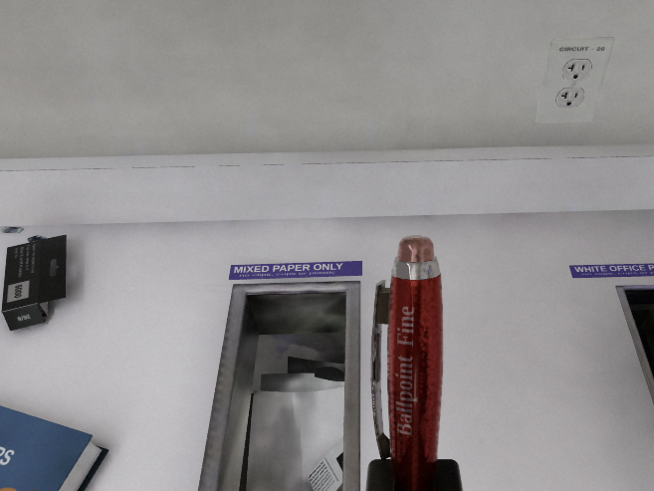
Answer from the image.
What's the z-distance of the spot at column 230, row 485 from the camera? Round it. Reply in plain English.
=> I'd say 69 centimetres.
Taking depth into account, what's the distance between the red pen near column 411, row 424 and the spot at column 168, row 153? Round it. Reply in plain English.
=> Straight line: 76 centimetres.
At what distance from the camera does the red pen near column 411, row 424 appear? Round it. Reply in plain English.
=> Somewhere near 14 centimetres.
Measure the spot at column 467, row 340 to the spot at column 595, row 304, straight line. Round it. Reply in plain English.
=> About 17 centimetres.
